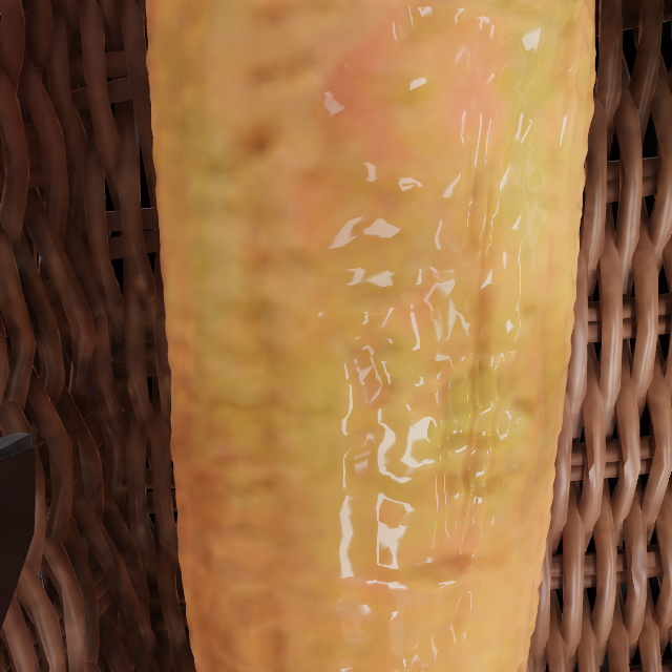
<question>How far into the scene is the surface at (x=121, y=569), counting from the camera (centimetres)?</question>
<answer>12.0 centimetres.</answer>
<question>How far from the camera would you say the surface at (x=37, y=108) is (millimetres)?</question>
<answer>104 millimetres.</answer>
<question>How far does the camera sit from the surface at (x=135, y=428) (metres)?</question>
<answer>0.121 metres.</answer>
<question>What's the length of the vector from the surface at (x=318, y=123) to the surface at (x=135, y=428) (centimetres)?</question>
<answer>7.5 centimetres.</answer>
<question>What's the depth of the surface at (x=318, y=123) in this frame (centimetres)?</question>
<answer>6.1 centimetres.</answer>
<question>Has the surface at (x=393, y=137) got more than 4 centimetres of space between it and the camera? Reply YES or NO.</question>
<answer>YES.</answer>
